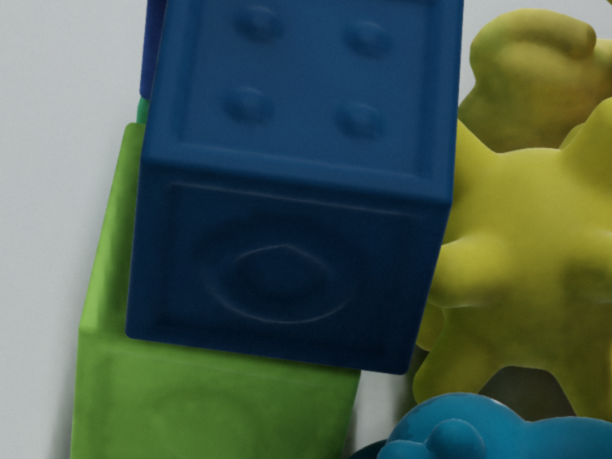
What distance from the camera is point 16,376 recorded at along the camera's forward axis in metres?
0.485

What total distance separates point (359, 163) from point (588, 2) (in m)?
0.198

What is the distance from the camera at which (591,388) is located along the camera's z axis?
462 mm

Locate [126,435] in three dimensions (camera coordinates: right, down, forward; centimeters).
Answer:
(-3.6, 4.2, 45.6)

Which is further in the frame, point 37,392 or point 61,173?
point 61,173

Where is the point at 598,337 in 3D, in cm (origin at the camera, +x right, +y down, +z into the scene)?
(6.0, 2.2, 46.2)

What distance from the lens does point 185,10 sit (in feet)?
1.345

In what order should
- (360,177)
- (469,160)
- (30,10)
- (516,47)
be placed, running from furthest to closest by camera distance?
1. (30,10)
2. (516,47)
3. (469,160)
4. (360,177)

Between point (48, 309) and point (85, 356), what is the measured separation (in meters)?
0.064

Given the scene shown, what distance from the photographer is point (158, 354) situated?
43.1 centimetres

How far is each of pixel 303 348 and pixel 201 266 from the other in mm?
29

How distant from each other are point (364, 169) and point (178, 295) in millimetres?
48

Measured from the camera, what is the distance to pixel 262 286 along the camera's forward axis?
414mm

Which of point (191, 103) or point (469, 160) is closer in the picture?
point (191, 103)

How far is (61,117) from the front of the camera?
0.532m

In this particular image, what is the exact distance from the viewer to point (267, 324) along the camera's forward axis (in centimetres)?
42.3

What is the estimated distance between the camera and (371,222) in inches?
15.63
